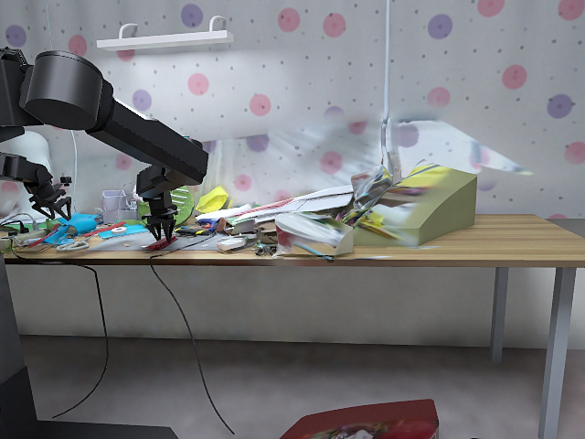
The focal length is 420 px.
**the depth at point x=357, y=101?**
5.5 ft

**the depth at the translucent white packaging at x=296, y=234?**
4.0 ft

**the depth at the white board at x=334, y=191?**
5.2 ft

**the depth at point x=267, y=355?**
6.7 ft

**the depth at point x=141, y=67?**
5.7 ft

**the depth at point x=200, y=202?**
5.7 ft

